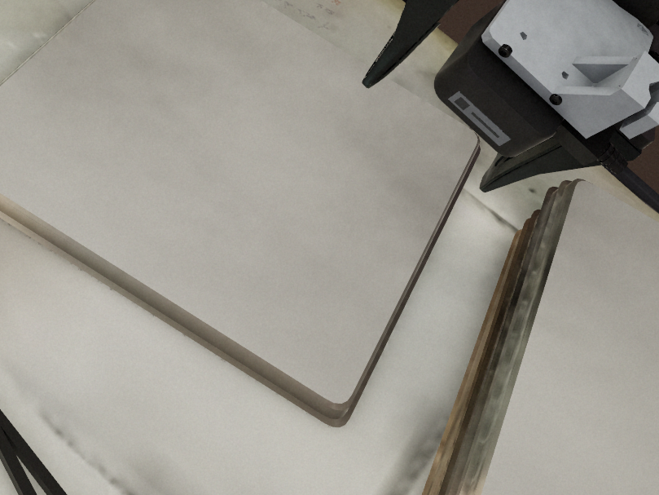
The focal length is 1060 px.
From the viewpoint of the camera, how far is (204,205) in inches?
19.15

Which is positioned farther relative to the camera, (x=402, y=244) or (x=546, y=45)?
(x=402, y=244)

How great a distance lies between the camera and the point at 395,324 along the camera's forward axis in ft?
1.641

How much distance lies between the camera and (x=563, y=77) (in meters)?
0.367

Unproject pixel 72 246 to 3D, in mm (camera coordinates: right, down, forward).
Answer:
(-110, 0, 448)

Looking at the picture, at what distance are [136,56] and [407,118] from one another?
0.152 metres

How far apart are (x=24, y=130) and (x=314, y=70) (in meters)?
0.170

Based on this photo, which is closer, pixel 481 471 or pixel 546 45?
pixel 546 45

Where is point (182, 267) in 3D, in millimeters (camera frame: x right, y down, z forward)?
(-65, 9, 461)

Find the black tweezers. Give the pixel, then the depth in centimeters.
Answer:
(5, 447), 38.7 centimeters

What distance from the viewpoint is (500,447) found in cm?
41.5

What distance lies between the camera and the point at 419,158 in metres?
0.563

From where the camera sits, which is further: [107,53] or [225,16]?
[225,16]

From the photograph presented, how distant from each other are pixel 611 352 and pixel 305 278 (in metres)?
0.138

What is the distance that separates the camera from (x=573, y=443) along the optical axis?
43.0cm

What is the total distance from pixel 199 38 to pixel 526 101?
0.241 metres

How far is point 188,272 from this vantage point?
0.461 metres

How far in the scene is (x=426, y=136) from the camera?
575mm
